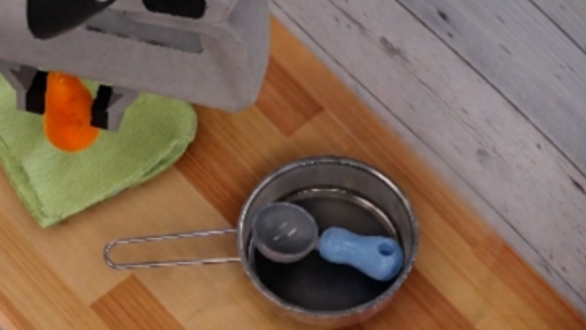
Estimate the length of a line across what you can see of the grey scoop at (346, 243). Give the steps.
True span ≈ 8.3 cm
Opposite edges: (251, 226), (401, 253)
Span in the image = sqrt((401 - 251)^2 + (253 - 226)^2) = 152 px
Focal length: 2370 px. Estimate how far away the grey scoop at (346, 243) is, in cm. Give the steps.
Depth = focal length * true span / span in the image = 2370 * 8.3 / 152 = 129.4 cm
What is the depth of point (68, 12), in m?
1.02
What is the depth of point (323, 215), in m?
1.31
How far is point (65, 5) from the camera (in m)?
1.02
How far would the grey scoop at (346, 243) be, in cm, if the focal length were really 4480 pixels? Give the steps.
Depth = focal length * true span / span in the image = 4480 * 8.3 / 152 = 244.6 cm
